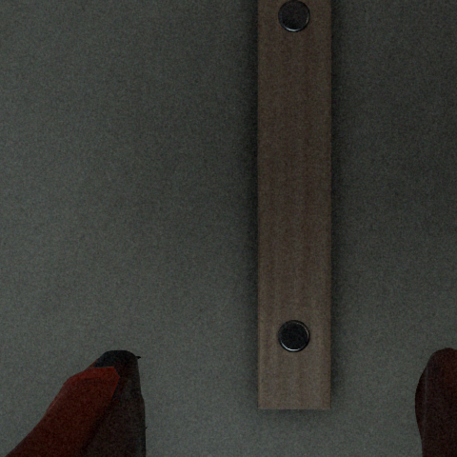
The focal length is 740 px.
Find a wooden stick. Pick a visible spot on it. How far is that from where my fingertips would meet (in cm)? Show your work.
Where the fingertips would meet: pixel (283, 389), depth ≈ 12.9 cm
Wooden stick: pixel (304, 222), depth ≈ 17.1 cm
Forward = object depth - fingertip depth = 17.1 - 12.9 = 4.2 cm
Right of the fingertips ≈ 0.4 cm
Down from the fingertips ≈ -2.9 cm
Distance = √(forward² + right² + down²) = √(4.2² + 0.4² + (-2.9)²) = 5.1 cm
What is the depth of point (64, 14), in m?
0.18
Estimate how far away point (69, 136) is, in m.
0.18
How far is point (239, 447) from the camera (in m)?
0.18
